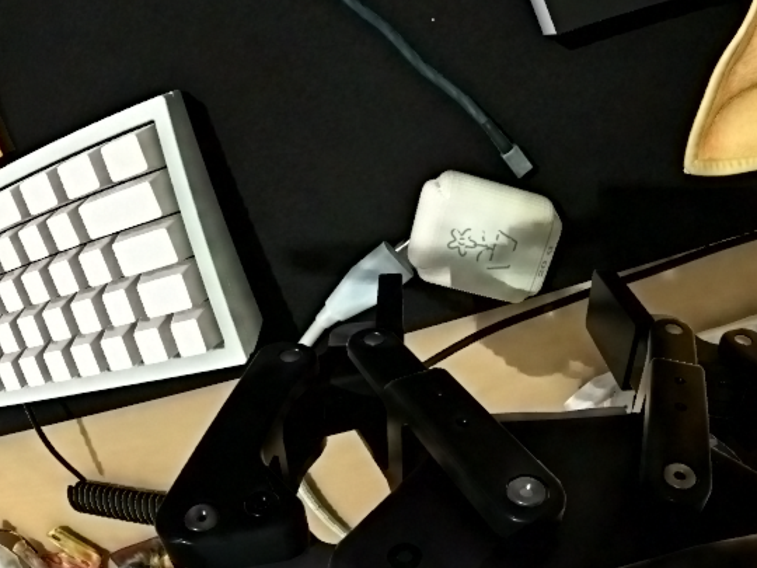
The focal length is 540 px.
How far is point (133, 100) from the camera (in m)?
0.20
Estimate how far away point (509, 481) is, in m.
0.08
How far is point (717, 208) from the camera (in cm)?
21.8
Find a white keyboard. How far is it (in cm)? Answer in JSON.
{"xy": [129, 272], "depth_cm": 20.2}
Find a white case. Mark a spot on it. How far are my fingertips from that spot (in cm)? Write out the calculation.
Where the fingertips would meet: pixel (496, 291), depth ≈ 17.1 cm
White case: pixel (485, 237), depth ≈ 20.5 cm
Forward = object depth - fingertip depth = 20.5 - 17.1 = 3.4 cm
Right of the fingertips ≈ 0.3 cm
Down from the fingertips ≈ -2.1 cm
Distance = sqrt(forward^2 + right^2 + down^2) = sqrt(3.4^2 + 0.3^2 + (-2.1)^2) = 4.0 cm
